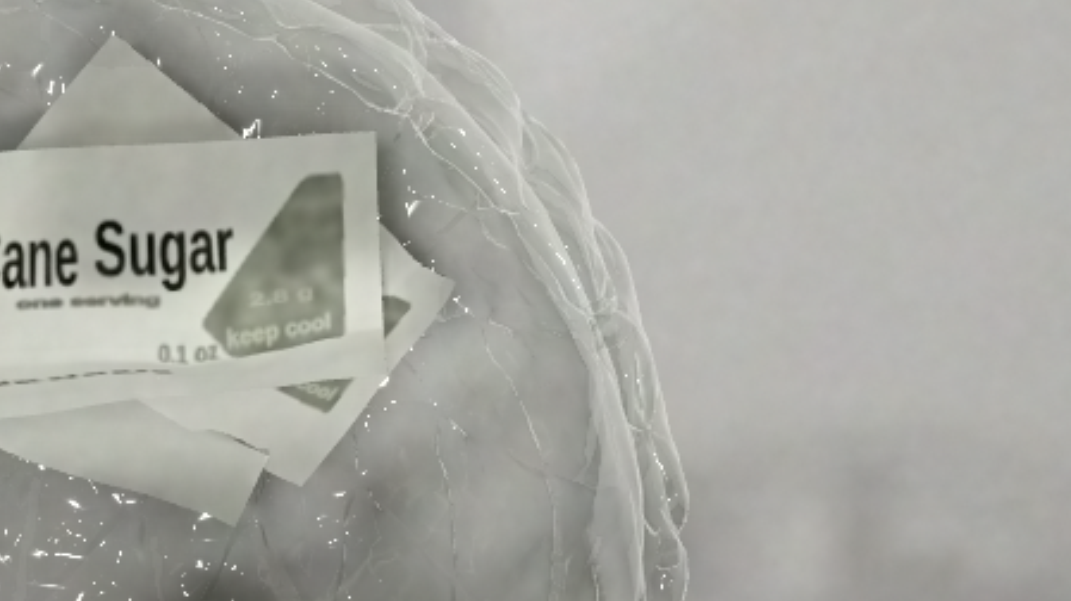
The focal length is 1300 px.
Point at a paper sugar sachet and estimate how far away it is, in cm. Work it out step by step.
Position in the image: (270, 294)
Opposite edges: (133, 145), (146, 397)
Apparent span = sqrt((146 - 133)^2 + (397 - 145)^2) = 252 px
Actual span: about 3.2 cm
Depth = focal length * actual span / apparent span = 1300 * 3.2 / 252 = 16.5 cm
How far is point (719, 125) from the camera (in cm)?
16.7
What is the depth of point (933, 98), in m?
0.165
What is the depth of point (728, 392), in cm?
18.3
